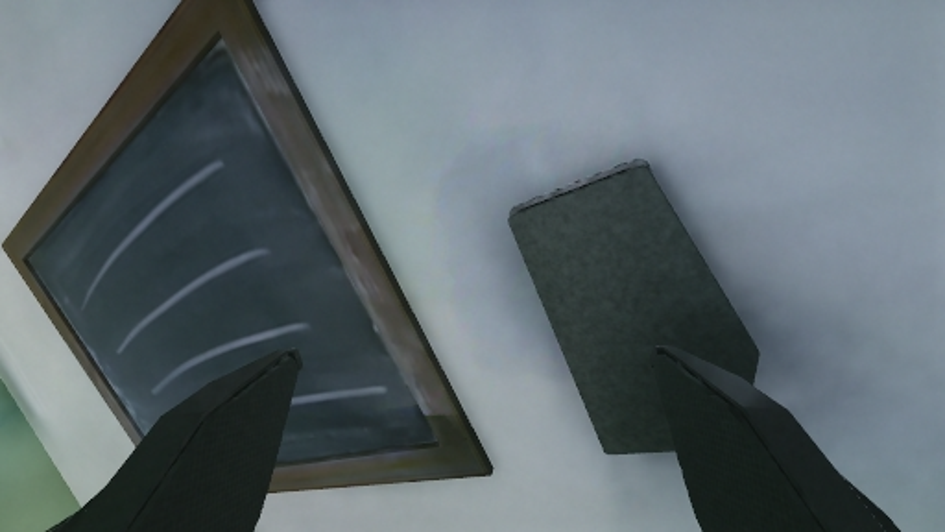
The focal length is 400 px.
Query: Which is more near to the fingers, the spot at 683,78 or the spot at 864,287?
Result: spot at 683,78
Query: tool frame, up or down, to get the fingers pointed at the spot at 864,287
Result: down
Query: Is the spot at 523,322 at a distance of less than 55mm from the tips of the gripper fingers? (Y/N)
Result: N
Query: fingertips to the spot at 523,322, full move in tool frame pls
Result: right by 25mm / down by 59mm / forward by 81mm
